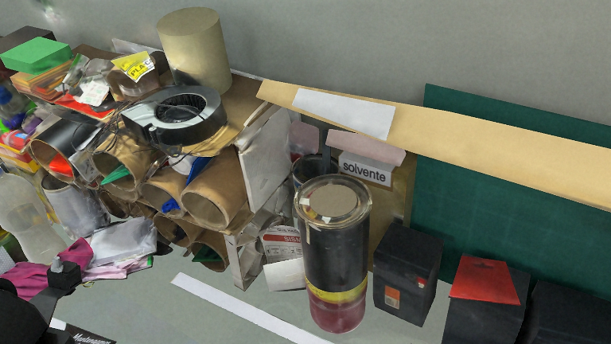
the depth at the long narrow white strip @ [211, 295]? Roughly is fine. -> 90 centimetres
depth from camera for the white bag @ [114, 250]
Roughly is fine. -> 96 centimetres
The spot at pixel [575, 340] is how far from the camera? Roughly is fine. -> 63 centimetres
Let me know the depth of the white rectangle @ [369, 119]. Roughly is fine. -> 64 centimetres
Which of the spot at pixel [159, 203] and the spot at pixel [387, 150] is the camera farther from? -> The spot at pixel [159, 203]
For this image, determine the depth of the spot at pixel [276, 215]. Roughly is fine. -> 88 centimetres
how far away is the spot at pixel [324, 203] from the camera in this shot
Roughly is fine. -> 67 centimetres
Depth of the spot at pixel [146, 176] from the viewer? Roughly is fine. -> 76 centimetres
